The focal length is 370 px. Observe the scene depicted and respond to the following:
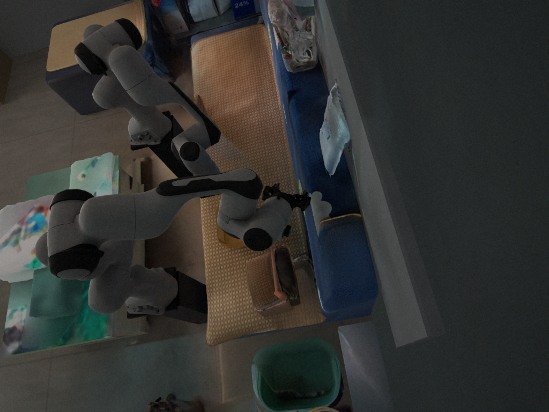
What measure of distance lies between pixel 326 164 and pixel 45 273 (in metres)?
1.319

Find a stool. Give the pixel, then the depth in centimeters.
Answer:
(154, 404), 165.3 centimeters

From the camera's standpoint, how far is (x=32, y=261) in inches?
63.31

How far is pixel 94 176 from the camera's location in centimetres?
186.8

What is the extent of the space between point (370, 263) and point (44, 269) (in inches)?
55.37

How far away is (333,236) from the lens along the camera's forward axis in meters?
1.172

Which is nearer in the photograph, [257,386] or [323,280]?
[323,280]

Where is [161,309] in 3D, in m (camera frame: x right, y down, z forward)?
(-0.440, 0.403, 1.426)

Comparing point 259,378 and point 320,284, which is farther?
point 259,378

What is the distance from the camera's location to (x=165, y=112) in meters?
1.821

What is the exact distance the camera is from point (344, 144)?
1.081 metres

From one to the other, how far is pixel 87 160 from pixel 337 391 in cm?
164.6

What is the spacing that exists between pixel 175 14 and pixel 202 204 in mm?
1546

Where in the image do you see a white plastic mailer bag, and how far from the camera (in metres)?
(336, 130), 1.103 metres

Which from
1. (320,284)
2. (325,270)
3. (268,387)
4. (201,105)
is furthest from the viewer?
(201,105)

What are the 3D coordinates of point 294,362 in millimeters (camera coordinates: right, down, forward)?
(95, 758, 1774)

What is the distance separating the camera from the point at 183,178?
34.83 inches

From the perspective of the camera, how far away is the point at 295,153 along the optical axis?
153.4 cm

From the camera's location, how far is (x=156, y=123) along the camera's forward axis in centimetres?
169.9
